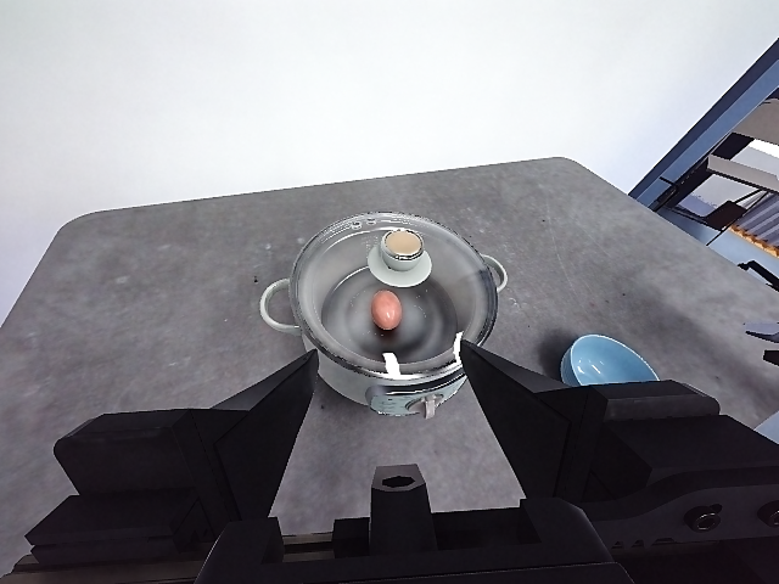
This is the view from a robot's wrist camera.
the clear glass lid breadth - 0.226 meters
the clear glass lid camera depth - 0.252 meters
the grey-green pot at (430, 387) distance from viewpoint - 0.230 meters
